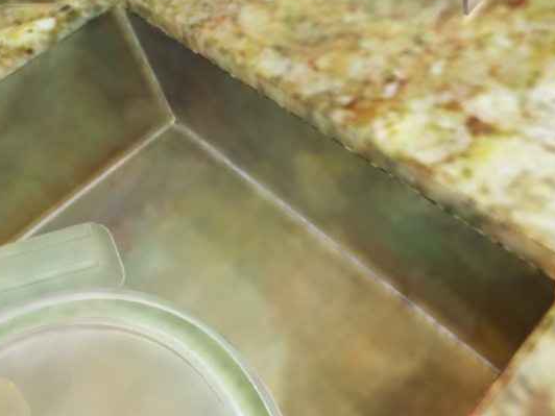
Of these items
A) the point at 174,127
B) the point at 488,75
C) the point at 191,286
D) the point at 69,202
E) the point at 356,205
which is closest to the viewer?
the point at 488,75

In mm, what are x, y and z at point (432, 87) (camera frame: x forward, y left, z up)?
(278, -88, 68)

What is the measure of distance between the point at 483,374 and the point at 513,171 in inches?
6.33

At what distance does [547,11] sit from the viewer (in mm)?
296

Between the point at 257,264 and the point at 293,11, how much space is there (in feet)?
0.635

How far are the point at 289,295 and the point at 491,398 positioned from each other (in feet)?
0.694

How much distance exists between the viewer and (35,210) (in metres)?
0.455

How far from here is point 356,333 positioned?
0.359 metres

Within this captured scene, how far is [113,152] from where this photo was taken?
1.577ft

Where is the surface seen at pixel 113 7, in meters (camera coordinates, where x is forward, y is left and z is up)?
(0.408, 0.133, 0.163)

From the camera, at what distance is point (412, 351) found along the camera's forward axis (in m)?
0.345

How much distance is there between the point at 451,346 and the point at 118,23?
0.366m

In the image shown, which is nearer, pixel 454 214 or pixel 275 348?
pixel 454 214

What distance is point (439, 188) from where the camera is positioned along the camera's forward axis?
0.248 m

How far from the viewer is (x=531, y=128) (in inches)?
9.89

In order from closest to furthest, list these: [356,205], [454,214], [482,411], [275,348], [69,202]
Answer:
[482,411] → [454,214] → [356,205] → [275,348] → [69,202]

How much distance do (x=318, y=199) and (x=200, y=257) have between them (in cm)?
11.7

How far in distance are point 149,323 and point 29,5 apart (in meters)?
0.329

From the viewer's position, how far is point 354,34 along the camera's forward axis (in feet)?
1.029

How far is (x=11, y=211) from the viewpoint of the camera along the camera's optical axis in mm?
439

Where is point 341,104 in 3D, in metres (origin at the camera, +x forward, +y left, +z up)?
(0.282, -0.037, 0.059)

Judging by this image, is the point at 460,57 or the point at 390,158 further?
the point at 460,57

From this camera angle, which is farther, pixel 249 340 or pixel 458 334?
pixel 249 340
